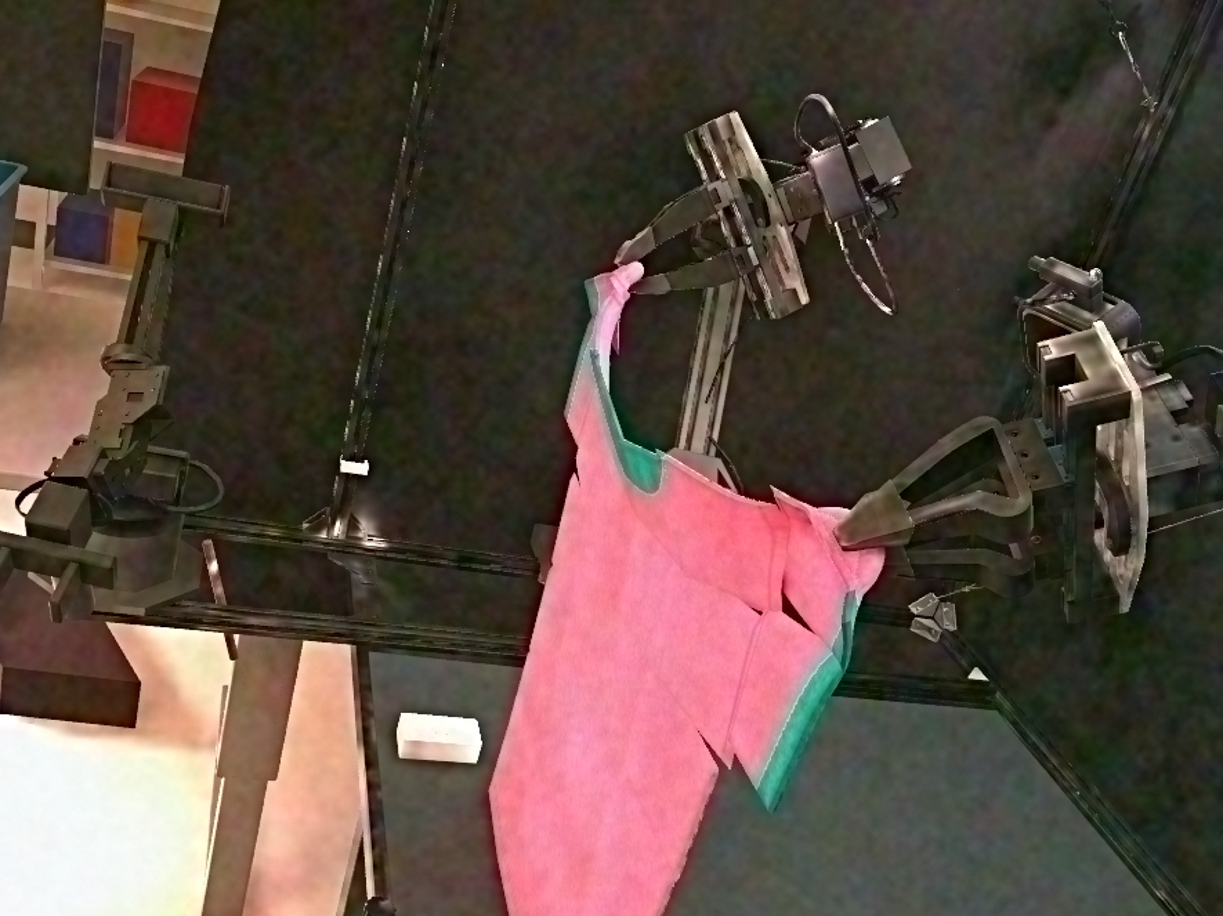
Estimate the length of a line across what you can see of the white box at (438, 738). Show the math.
True size ≈ 7.3 cm
Endpoints: (396, 734), (480, 742)
Size in the image = √((480 − 396)² + (742 − 734)²) = 84 px
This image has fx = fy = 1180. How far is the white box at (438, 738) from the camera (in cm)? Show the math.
Distance = focal length × true size ÷ size in the image = 1180 × 7.3 ÷ 84 = 102.5 cm
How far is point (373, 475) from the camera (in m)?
1.291
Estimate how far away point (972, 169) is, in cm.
124.5
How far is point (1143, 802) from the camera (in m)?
1.136
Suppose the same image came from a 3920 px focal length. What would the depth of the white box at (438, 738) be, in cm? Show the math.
Distance = focal length × true size ÷ size in the image = 3920 × 7.3 ÷ 84 = 340.7 cm
